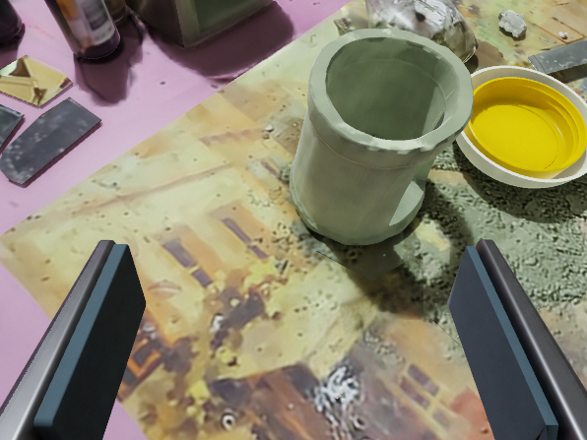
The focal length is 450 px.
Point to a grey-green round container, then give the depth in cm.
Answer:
[357,184], 18.9 cm

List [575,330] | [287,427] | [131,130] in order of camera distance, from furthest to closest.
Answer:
[131,130] → [575,330] → [287,427]

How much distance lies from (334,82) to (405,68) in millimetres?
34

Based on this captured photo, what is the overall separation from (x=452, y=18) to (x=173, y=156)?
18.7cm

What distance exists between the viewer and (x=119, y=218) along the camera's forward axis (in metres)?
0.231

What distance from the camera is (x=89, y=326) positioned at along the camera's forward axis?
0.280 ft

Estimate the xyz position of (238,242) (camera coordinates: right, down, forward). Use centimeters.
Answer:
(-2.8, 1.2, 22.9)

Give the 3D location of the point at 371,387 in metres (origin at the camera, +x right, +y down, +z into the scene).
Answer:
(0.035, 0.075, 0.201)

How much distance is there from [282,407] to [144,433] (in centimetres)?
5.8

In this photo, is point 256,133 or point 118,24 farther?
point 118,24

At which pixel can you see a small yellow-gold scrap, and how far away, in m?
(43, 82), 0.269 m

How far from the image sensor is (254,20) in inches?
12.20

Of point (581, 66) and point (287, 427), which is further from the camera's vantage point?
point (581, 66)

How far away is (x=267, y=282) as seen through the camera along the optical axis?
220 mm

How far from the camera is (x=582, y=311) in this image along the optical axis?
225mm

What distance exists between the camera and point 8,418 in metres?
0.071

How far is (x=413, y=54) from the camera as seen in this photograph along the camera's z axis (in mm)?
199

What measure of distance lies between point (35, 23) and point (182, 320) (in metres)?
0.228

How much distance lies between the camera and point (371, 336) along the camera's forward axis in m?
0.212
